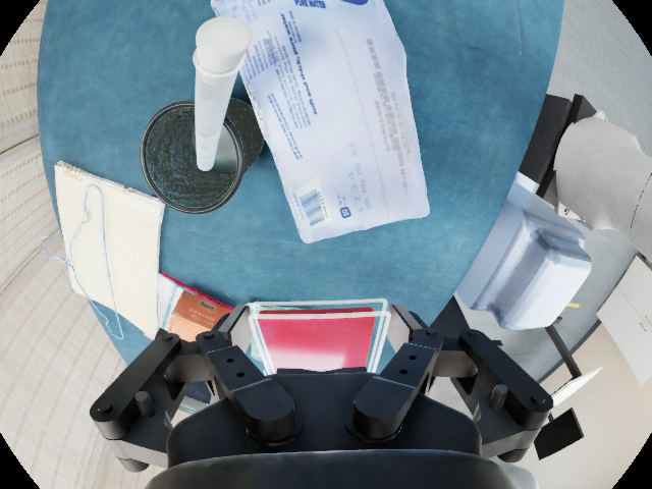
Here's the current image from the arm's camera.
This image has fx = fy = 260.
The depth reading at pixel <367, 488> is 18 mm.
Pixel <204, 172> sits 248 mm from the camera.
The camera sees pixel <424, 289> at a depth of 380 mm.
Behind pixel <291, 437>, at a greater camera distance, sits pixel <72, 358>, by 396 mm.
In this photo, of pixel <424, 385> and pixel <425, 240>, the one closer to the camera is pixel <424, 385>.
